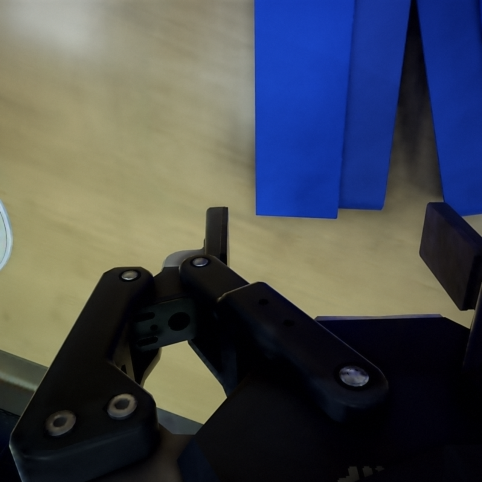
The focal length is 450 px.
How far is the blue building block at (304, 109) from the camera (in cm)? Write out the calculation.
Physical size ≈ 5.9 cm
Endpoints: (255, 109), (396, 109)
Size in the image = 396 − 255 = 141 px
Depth = focal length × physical size / size in the image = 450 × 5.9 / 141 = 18.8 cm
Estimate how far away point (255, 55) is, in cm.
18.5
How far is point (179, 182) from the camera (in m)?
0.250
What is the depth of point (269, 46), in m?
0.182
